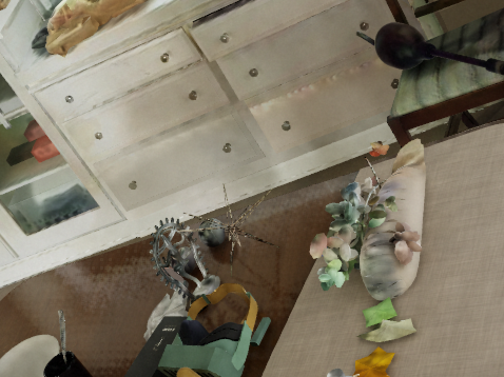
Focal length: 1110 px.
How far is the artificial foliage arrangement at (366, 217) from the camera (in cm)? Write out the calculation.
Real size ≈ 19.7 cm
Opposite edges: (332, 215), (422, 221)
Size in pixels = √((422 - 332)² + (221 - 215)²) = 90 px
Depth = focal length · real size / size in pixels = 1110 · 19.7 / 90 = 243.0 cm
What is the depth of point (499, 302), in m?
2.03
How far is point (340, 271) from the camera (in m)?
2.27
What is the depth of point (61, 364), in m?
2.52
